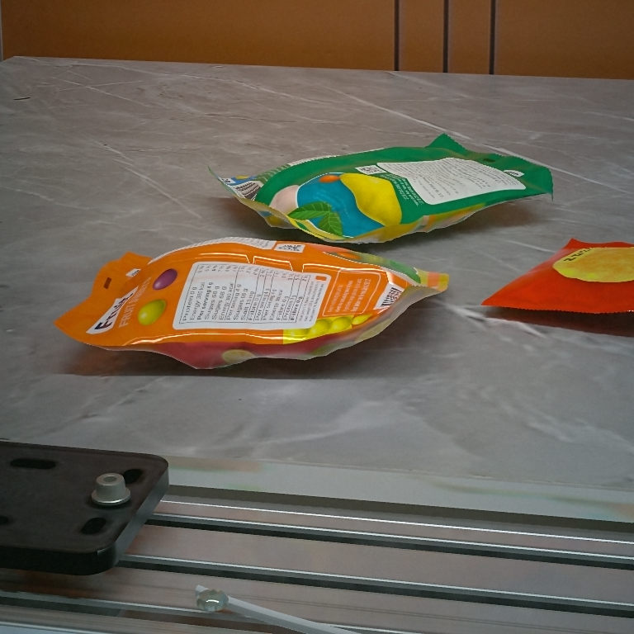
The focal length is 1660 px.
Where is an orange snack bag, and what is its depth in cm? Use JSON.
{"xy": [243, 298], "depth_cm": 67.9}
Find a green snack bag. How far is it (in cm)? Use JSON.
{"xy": [333, 186], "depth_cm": 83.7}
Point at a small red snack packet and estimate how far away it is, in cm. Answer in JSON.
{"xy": [606, 272], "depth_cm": 72.7}
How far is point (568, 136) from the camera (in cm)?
104.2
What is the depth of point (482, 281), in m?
0.782
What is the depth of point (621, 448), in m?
0.605
